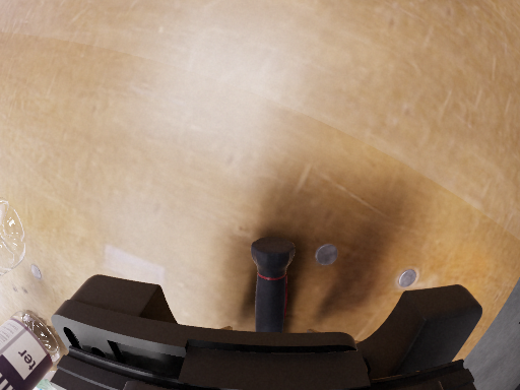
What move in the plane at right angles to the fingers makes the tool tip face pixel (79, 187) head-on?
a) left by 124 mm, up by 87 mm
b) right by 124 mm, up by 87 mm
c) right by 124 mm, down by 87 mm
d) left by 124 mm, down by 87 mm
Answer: a
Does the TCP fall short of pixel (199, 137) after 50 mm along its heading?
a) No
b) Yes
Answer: a
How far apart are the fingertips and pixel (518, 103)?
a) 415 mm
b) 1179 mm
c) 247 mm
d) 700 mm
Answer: c
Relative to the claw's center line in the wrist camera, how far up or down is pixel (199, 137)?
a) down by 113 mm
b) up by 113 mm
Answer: b
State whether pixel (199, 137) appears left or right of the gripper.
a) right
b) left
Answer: b
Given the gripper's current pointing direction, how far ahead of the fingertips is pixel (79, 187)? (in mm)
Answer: 22 mm
